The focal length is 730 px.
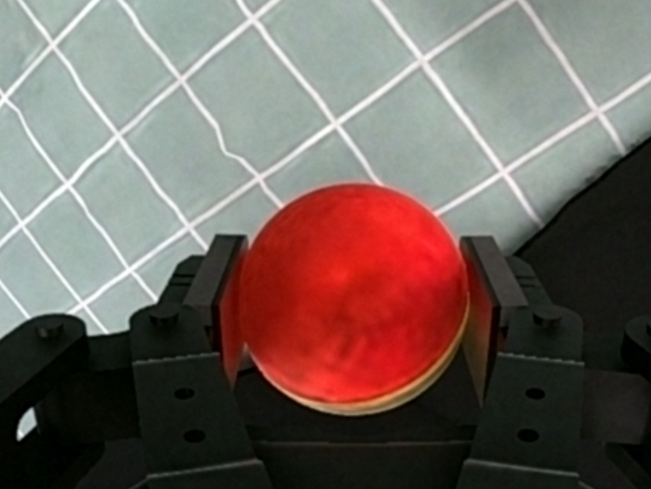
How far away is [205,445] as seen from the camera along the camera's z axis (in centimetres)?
7.9

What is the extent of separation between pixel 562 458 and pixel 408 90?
17.7cm

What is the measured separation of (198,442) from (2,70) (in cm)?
25.0

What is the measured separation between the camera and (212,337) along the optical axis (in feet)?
0.414

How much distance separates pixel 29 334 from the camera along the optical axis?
110 millimetres

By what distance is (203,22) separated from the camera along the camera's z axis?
24.3 centimetres

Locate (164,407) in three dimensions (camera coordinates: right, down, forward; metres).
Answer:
(-0.020, 0.020, 0.086)

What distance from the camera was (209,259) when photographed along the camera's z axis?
143 mm

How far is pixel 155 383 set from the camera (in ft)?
0.297

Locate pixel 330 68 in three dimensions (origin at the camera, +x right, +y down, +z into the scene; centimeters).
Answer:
(0.2, -5.9, 23.9)

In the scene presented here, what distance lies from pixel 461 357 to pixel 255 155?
0.105 meters

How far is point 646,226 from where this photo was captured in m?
0.222

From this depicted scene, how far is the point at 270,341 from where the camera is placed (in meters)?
0.137

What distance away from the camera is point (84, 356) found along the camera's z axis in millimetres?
112

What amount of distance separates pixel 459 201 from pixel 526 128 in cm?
3.5

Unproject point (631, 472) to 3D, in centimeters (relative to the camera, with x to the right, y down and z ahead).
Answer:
(5.0, 3.9, 11.0)
